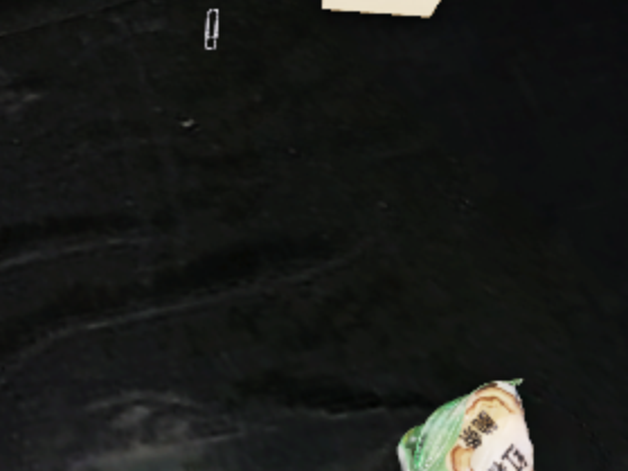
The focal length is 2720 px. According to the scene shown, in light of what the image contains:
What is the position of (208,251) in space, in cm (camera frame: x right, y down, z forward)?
(-6.6, 1.0, 170.8)

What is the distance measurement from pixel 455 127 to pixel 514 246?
8.5cm

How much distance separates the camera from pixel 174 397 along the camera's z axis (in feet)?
5.519

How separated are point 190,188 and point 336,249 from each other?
0.328ft

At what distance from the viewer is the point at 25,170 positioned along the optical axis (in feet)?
5.584

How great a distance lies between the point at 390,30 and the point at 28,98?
0.239 meters

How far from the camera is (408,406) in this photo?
170.5 centimetres

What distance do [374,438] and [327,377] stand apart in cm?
4.8

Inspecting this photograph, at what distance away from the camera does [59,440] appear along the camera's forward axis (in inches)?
65.52

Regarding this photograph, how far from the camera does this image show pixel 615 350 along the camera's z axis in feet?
5.692

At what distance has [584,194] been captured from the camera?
1.757 meters

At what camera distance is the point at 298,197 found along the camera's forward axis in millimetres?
1726

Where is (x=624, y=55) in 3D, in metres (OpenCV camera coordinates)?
(0.201, -0.117, 1.785)

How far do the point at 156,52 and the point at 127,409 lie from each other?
0.232 m

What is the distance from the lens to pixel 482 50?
1770 mm

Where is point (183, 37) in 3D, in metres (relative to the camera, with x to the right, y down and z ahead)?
(-0.083, -0.127, 1.740)

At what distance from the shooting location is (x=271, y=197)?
1.723 m
